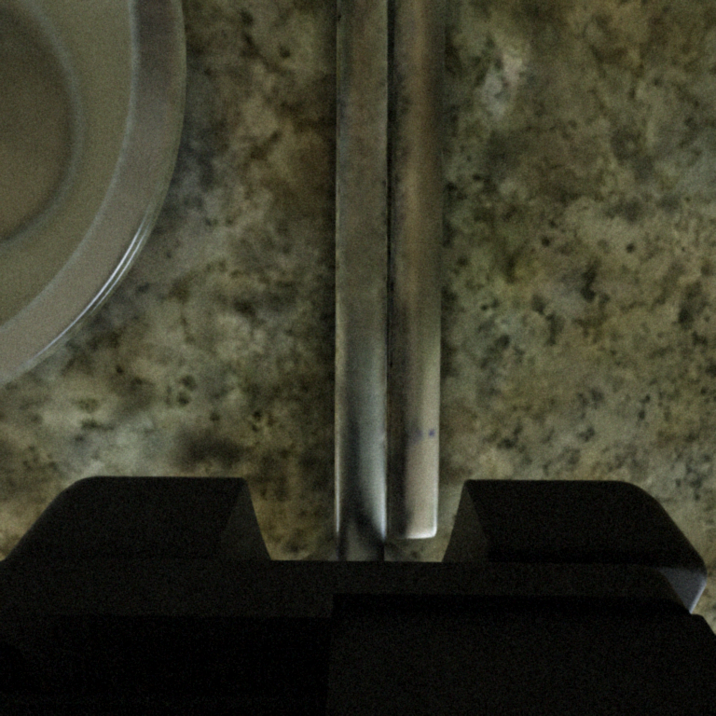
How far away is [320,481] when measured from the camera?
151 mm

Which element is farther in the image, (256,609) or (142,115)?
(142,115)

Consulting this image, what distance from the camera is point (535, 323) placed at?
0.154m

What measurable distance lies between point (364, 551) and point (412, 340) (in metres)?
0.067

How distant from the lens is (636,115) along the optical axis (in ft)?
0.487

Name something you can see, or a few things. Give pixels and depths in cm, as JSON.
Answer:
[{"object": "silver utensil", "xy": [365, 183], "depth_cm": 12.5}]

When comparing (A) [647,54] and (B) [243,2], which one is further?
(A) [647,54]

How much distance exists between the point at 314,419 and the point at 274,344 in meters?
0.027

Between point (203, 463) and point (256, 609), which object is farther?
point (203, 463)

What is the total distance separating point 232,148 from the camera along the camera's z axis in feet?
0.428

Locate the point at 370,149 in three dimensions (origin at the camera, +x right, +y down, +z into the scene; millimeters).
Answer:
(3, -56, 124)

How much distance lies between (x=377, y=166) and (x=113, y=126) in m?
0.064

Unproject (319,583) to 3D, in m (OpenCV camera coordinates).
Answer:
(-0.003, 0.018, 0.037)

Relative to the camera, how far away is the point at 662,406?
0.550 ft

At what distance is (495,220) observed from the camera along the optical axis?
14.6 centimetres

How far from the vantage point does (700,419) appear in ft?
0.562

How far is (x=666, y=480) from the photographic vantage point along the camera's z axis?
0.173 metres

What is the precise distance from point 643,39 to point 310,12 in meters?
0.105
